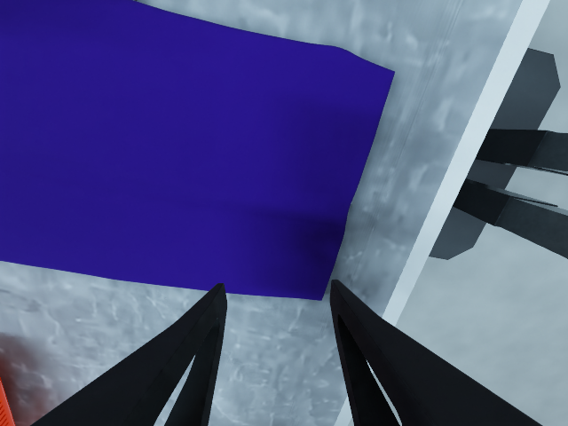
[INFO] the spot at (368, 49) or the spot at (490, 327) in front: The spot at (368, 49).
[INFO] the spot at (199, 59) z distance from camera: 14.8 centimetres.
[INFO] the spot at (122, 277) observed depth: 20.5 centimetres.
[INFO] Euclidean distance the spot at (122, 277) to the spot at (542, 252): 159.0 centimetres.
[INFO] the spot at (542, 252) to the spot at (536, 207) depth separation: 76.1 centimetres.
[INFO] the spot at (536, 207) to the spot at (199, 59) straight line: 43.6 centimetres.
